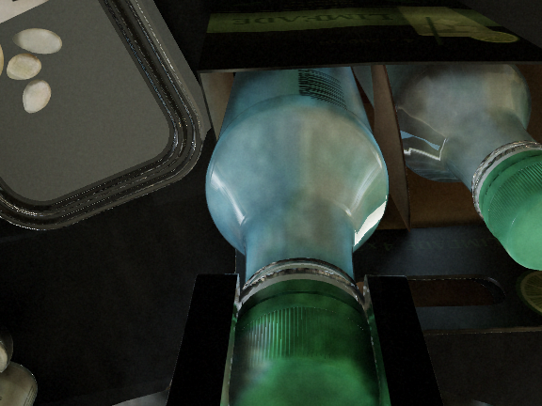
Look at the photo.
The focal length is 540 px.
**Question:** Where along the depth axis is the spot at (357, 321), counting from the camera? Roughly is fine.
**Answer:** It's roughly 3in from the lens.

**Question:** I'm trying to figure out if the spot at (272, 310) or the seed at (16, 68) is closer to the camera. Which?
**Answer:** The spot at (272, 310) is closer.

**Question:** Let me know whether the spot at (403, 227) is farther from the camera than 3.2in.
**Answer:** yes

**Question:** Please determine how far apart the seed at (16, 68) and the spot at (313, 330) are. Roughly is fine.
**Answer:** About 9in apart.

**Question:** Compute the depth of the spot at (234, 336) in camera coordinates. Roughly is fine.
**Answer:** Estimated at 4in.

**Question:** Range to the spot at (313, 330)? Roughly is fine.
**Answer:** The depth is 3in.

**Question:** What's the distance to the spot at (356, 313) from the camera position? Roughly is fine.
**Answer:** 4in or so.

**Question:** Give me the depth of the spot at (406, 392). Roughly is fine.
**Answer:** It's 3in away.

